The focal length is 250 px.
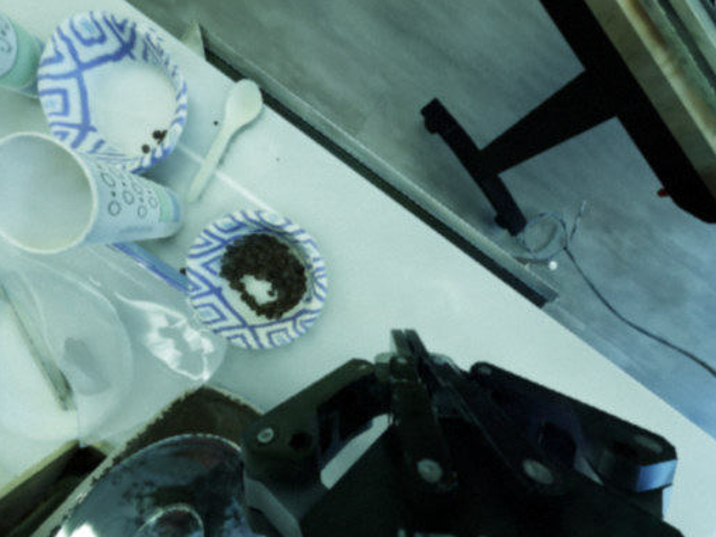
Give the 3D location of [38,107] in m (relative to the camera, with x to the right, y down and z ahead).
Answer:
(-0.364, -0.183, 0.289)

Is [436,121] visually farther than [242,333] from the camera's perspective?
Yes

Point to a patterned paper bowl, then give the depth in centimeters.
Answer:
(239, 331), 28.6 centimeters

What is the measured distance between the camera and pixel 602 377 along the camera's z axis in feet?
1.029

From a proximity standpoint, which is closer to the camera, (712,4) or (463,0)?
(712,4)

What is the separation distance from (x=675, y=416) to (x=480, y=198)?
3.124 ft

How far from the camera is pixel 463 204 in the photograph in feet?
3.692

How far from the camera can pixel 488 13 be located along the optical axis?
103.6 centimetres

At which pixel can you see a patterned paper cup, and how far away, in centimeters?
(61, 210), 23.2 centimeters

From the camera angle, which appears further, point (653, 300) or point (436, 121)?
point (653, 300)

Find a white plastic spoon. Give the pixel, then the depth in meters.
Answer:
(245,110), 0.283 meters

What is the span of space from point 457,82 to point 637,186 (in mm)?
898

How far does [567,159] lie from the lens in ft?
3.593

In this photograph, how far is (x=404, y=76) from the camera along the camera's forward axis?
106.9 cm

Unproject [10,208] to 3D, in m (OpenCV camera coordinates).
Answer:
(-0.275, -0.047, 0.200)

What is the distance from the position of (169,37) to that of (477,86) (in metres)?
1.177

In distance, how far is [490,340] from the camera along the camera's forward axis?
0.311 metres

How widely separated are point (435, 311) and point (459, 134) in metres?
0.896

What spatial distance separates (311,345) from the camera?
12.44 inches

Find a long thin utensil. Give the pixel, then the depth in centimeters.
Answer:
(35, 356), 30.8 centimeters

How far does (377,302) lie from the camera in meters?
0.308
